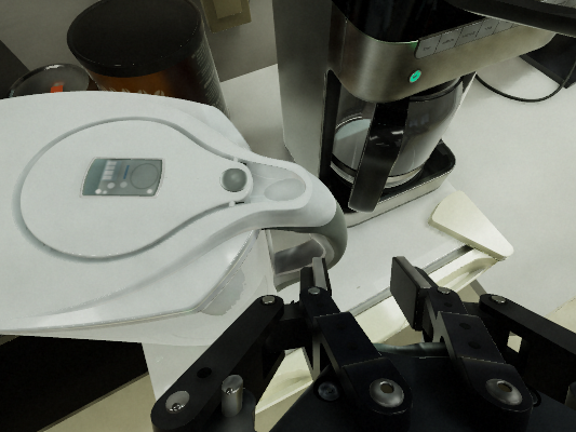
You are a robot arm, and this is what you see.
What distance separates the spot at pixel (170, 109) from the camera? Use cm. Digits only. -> 17.3
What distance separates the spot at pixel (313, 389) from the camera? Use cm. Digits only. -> 7.4
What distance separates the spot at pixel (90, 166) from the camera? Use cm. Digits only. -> 14.9
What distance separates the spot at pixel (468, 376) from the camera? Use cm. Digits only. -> 6.5
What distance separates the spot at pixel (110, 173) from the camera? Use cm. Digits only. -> 14.7
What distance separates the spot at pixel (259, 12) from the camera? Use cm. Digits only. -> 54.3
